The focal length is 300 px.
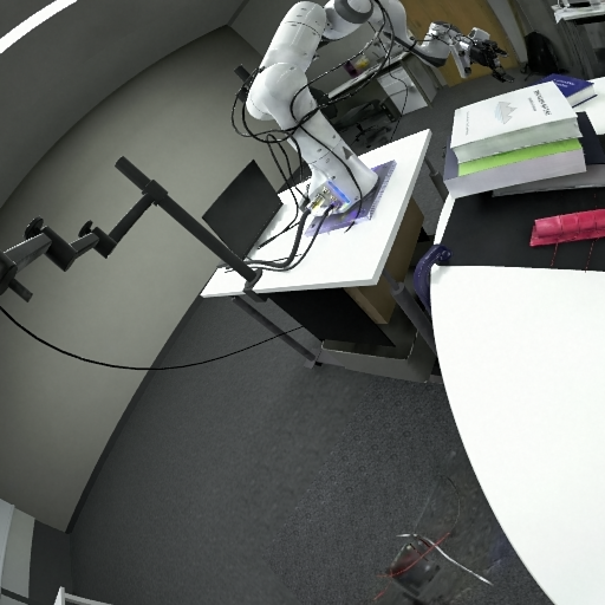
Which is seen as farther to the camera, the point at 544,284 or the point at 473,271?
the point at 473,271

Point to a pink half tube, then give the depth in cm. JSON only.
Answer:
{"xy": [542, 227], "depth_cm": 32.0}

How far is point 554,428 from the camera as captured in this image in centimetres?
21.1

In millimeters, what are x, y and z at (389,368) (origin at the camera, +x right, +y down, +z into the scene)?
(299, 226, 976)

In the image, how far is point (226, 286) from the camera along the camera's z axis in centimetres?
104.9

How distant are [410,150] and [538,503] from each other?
852 millimetres

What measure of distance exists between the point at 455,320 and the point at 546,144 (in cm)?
32.6

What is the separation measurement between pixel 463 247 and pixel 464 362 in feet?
0.690

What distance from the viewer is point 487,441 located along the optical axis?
0.259 meters

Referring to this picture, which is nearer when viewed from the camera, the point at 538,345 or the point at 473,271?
the point at 538,345

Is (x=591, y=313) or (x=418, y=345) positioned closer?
(x=591, y=313)

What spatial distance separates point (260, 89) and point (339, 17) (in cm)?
31.9

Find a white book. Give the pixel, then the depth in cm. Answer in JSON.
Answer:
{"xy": [487, 121], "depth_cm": 38.2}

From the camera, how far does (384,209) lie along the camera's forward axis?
63.9 centimetres

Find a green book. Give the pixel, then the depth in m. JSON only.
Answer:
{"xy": [479, 170], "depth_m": 0.387}

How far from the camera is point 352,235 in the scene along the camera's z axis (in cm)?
66.4

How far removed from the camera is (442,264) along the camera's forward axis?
45.9cm

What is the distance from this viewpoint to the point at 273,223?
44.30 inches

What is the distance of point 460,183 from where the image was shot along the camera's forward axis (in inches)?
16.74

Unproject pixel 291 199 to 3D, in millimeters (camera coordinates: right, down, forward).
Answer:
(-47, -430, 1182)
